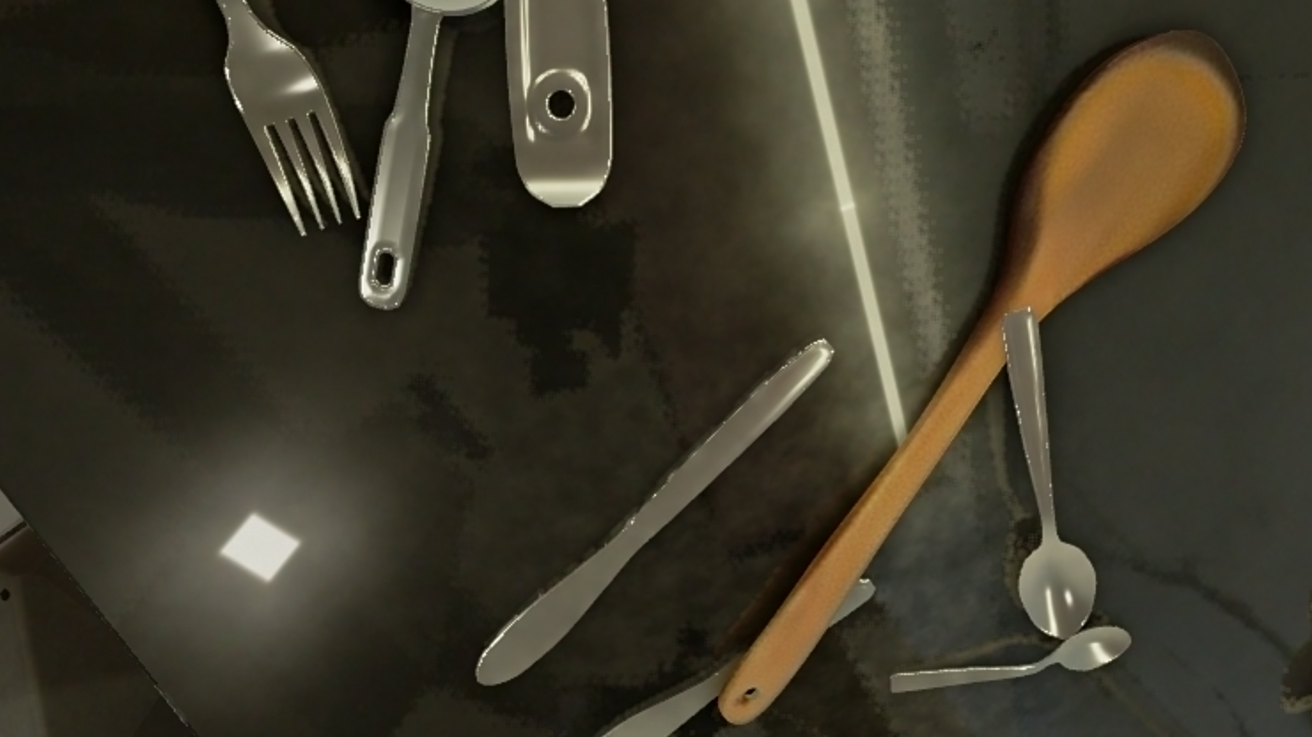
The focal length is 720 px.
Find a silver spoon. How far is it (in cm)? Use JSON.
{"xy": [1062, 597], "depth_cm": 31.9}
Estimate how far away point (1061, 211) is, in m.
0.254
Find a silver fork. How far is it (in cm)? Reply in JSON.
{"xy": [289, 91], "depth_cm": 20.7}
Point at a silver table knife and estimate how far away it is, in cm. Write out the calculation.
Pixel: (584, 585)
Opposite edges: (481, 683), (825, 340)
Apparent span = sqrt((825 - 481)^2 + (683 - 340)^2) = 486 px
True span ≈ 19.0 cm
Depth = focal length * true span / apparent span = 720 * 19.0 / 486 = 28.1 cm
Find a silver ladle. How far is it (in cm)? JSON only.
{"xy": [552, 162], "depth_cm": 22.5}
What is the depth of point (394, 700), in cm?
28.5
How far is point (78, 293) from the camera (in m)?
0.217
